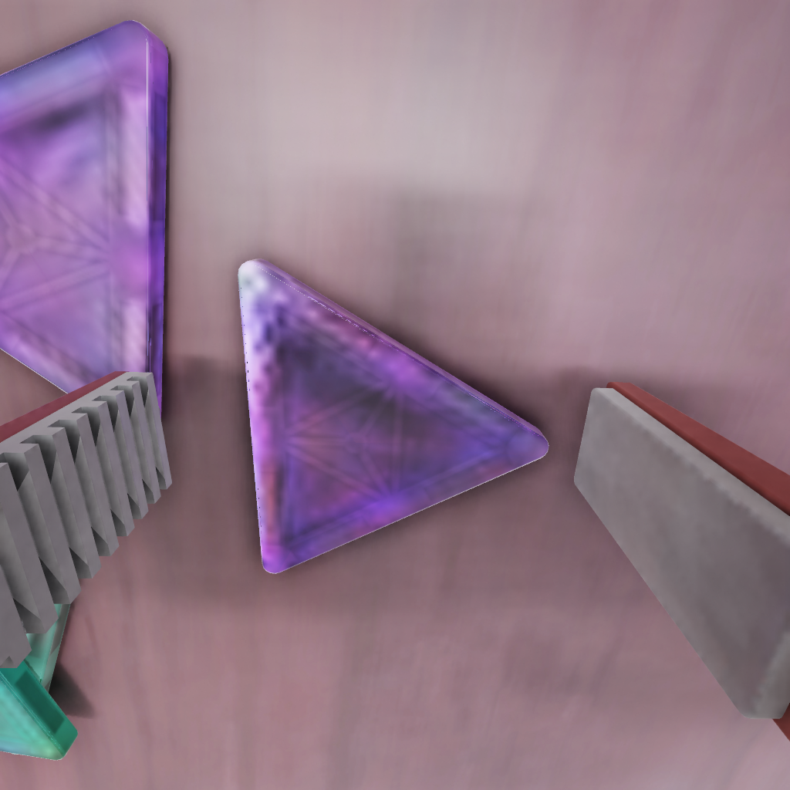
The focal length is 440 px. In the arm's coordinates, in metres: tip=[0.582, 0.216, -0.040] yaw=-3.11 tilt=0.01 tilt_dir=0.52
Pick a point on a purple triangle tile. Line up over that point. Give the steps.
Purple triangle tile: pixel (329, 402)
Spot straight below the gripper: (378, 399)
Offset right in the image ≈ -0.009 m
Offset up in the image ≈ -0.002 m
Image right, in the arm's axes = (cos(yaw), sin(yaw)) = (cos(-3.11), sin(-3.11)) = (-1.000, -0.032)
Image up, in the arm's axes = (-sin(yaw), cos(yaw)) = (0.032, -1.000)
Move = offset right · image right + offset up · image up = -0.009 · (-1.000, -0.032) + (-0.002) · (0.032, -1.000) = (0.009, 0.002) m
Target = tip + move = (0.582, 0.216) + (0.009, 0.002) = (0.591, 0.218) m
Length of the move = √(0.009² + 0.002²) = 0.009 m
Lined up before the move (within 0.02 m)? 0.009 < 0.02, so yes
